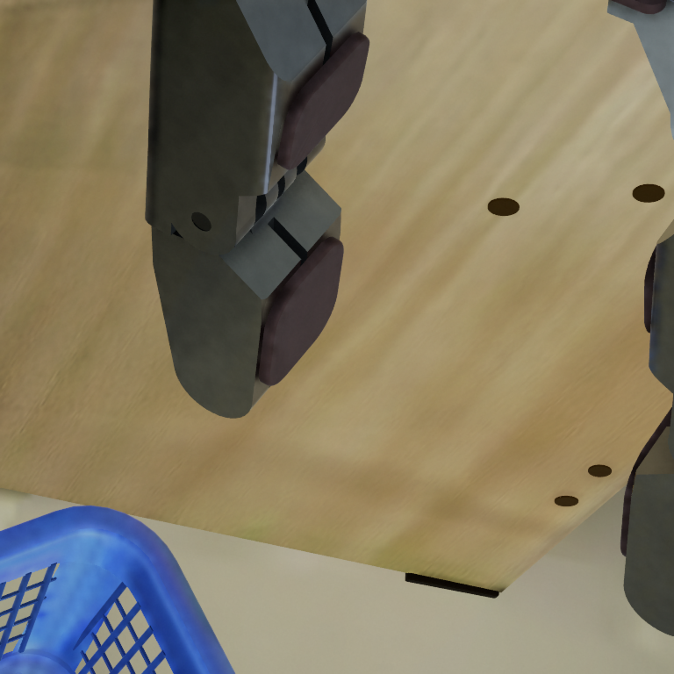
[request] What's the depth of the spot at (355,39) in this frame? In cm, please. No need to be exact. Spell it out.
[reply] fifty-three centimetres
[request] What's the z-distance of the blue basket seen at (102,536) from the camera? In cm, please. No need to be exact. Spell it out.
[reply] one hundred four centimetres
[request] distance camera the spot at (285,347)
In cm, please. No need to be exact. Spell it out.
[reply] fifty-eight centimetres
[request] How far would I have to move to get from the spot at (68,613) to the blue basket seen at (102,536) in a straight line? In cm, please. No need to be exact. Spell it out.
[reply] six centimetres
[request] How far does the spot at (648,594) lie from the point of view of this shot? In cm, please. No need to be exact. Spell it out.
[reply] fifty-six centimetres
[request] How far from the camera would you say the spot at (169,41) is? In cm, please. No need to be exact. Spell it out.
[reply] fifty-two centimetres
